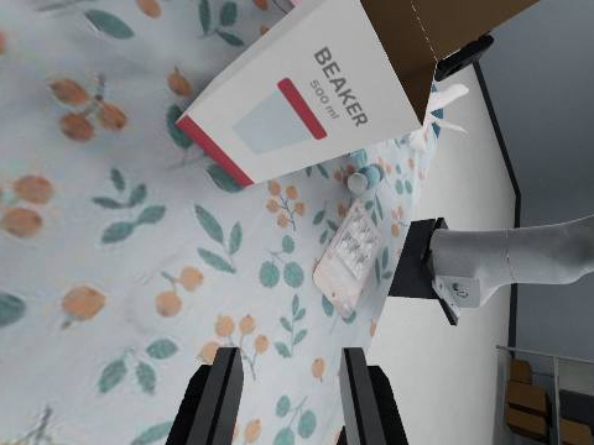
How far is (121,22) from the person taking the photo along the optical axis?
0.836 feet

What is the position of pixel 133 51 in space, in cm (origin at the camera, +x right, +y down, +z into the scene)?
(-14.9, -15.7, 25.8)

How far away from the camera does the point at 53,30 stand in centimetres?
22.1

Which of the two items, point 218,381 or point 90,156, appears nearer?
point 218,381

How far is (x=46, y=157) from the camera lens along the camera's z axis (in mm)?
208

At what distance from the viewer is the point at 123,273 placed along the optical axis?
231 millimetres

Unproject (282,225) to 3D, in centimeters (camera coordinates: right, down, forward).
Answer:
(-1.7, 0.4, 35.1)

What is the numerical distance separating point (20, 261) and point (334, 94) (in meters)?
0.24

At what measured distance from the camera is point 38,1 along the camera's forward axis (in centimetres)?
21.7

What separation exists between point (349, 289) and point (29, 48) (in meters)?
0.42

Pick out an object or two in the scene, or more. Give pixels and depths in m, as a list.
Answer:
- white pink feathery ornament (462, 89): 0.570 m
- white cardboard box (274, 97): 0.206 m
- teal toy hammer (374, 172): 0.442 m

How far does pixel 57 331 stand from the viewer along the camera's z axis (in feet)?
0.66

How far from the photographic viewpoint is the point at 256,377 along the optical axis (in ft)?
0.98

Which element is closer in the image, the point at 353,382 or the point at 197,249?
the point at 353,382

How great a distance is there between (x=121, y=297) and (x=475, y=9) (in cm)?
34.4

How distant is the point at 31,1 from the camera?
0.21 meters

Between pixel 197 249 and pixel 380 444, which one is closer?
pixel 380 444

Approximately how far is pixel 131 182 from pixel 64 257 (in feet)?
0.25
